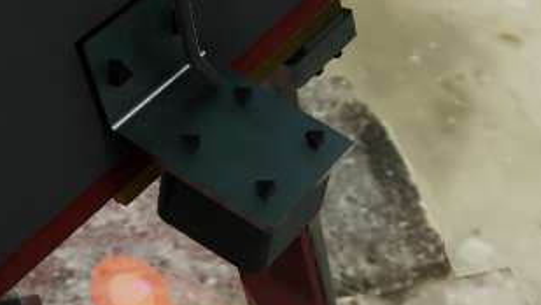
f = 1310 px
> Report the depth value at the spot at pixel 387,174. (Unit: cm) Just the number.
40.2
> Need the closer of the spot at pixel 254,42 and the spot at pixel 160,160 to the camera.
spot at pixel 160,160
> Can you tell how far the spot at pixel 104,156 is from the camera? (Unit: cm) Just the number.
23.6
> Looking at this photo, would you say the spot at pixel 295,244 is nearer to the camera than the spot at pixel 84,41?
No
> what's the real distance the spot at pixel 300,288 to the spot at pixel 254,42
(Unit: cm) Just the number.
7.9
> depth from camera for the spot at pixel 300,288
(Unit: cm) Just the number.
32.2
